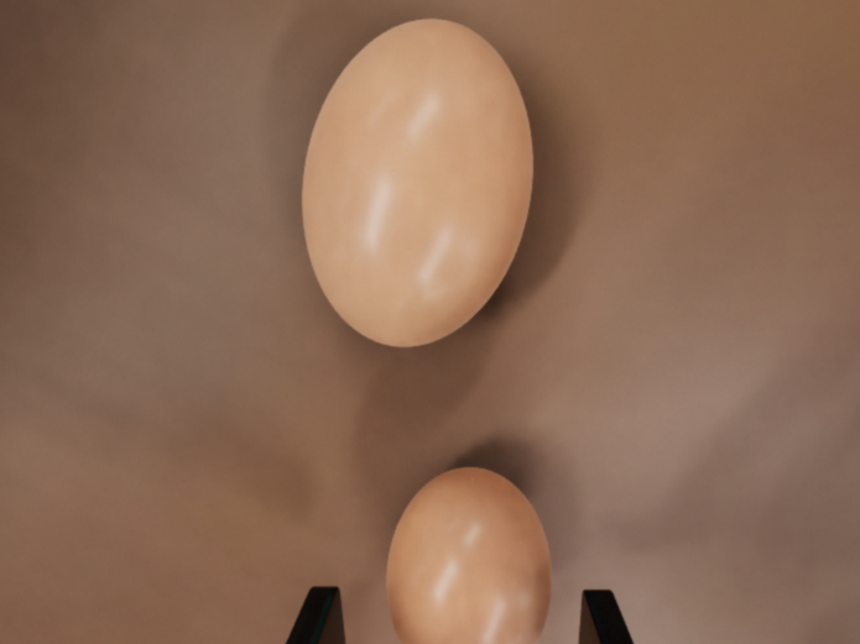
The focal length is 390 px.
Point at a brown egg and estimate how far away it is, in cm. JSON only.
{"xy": [467, 601], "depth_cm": 8.3}
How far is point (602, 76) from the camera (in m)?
0.09
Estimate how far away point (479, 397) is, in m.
0.12
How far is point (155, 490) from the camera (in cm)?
12.4
